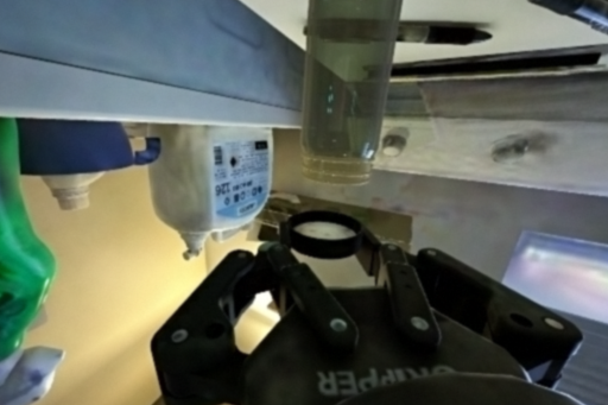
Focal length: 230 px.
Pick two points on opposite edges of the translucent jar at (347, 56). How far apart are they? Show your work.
Real size ≈ 4.5 cm
Endpoints: (305, 50), (391, 64)
Size in pixels = √((391 - 305)² + (64 - 50)²) = 87 px
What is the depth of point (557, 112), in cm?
28.8
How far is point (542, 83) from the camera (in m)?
0.285
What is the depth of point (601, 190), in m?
0.364
